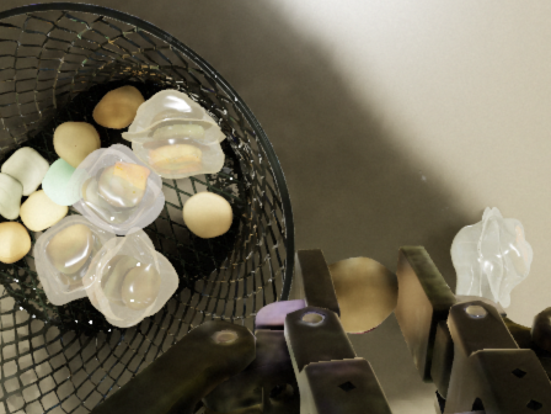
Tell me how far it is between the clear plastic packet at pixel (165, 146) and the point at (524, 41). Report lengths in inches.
7.5
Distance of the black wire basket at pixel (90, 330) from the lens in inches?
12.7
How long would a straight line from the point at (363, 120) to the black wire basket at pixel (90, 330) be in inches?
7.4
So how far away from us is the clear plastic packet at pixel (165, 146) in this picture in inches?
10.4
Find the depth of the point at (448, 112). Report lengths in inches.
11.8
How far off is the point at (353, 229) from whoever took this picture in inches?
12.4
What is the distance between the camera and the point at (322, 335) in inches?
4.6
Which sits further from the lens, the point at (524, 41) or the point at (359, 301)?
point at (524, 41)
